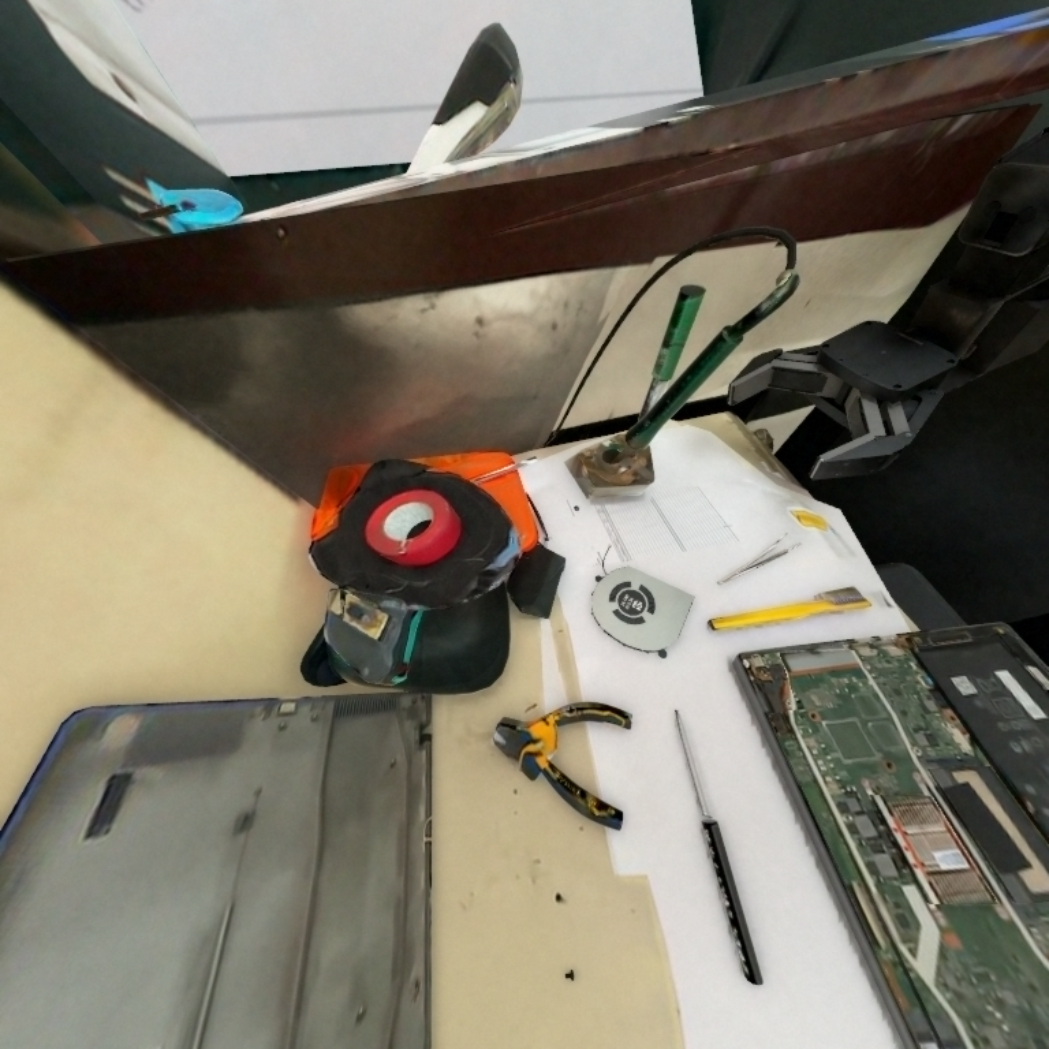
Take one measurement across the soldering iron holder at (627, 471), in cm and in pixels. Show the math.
Real size ≈ 9.8 cm
Edges: (577, 486), (651, 454)
Size in the image = sqrt((651 - 577)^2 + (486 - 454)^2) = 81 px
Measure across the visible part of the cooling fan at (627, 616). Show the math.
Real size ≈ 8.0 cm
Edges: (613, 639), (652, 576)
Size in the image = sqrt((652 - 613)^2 + (639 - 576)^2) = 74 px
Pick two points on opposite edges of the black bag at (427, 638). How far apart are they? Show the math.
Real size ≈ 16.9 cm
Edges: (311, 643), (510, 636)
Size in the image = sqrt((510 - 311)^2 + (643 - 636)^2) = 199 px
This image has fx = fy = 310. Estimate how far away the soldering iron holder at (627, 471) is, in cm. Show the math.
Depth = focal length * real size / size in the image = 310 * 9.8 / 81 = 37.5 cm
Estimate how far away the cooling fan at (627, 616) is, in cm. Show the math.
Depth = focal length * real size / size in the image = 310 * 8.0 / 74 = 33.5 cm
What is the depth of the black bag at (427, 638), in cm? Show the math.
Depth = focal length * real size / size in the image = 310 * 16.9 / 199 = 26.3 cm
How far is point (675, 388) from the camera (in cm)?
25.7
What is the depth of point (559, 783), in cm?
24.2
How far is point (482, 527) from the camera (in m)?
0.27
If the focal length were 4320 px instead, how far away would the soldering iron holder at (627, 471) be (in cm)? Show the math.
Depth = focal length * real size / size in the image = 4320 * 9.8 / 81 = 522.7 cm
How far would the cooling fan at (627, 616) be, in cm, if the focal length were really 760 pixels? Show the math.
Depth = focal length * real size / size in the image = 760 * 8.0 / 74 = 82.2 cm
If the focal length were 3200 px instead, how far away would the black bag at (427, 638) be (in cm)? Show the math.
Depth = focal length * real size / size in the image = 3200 * 16.9 / 199 = 271.8 cm
